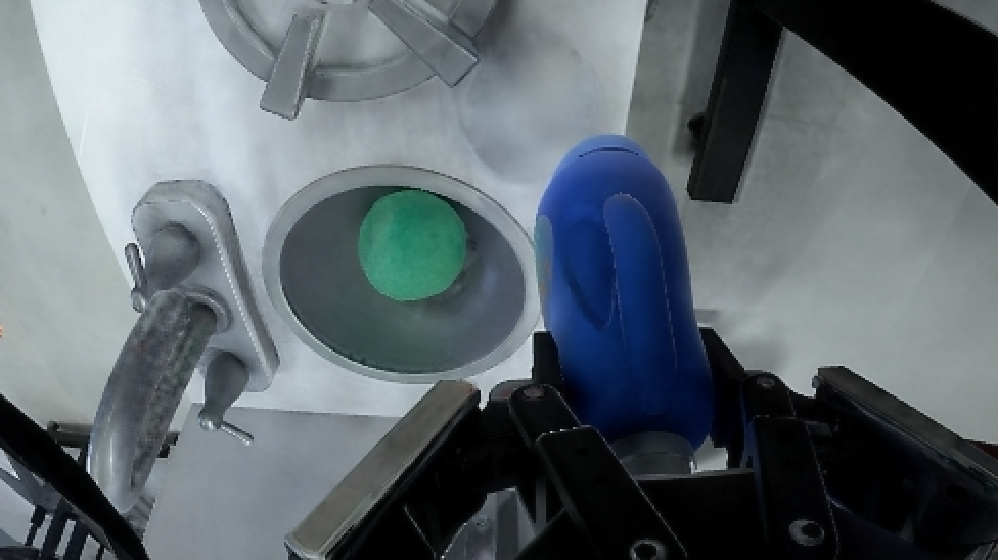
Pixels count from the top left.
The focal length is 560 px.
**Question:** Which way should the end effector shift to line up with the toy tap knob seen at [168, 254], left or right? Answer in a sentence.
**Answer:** Relative to my fingers, the toy tap knob seen at [168, 254] is on my left.

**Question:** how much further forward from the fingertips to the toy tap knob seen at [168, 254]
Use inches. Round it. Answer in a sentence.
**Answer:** Only counting the approach direction, the toy tap knob seen at [168, 254] is forward of the fingertip plane by 3 inches.

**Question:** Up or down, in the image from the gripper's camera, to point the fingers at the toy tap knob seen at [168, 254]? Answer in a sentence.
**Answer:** For the fingers to point right at the toy tap knob seen at [168, 254], the wrist-cam view says move up.

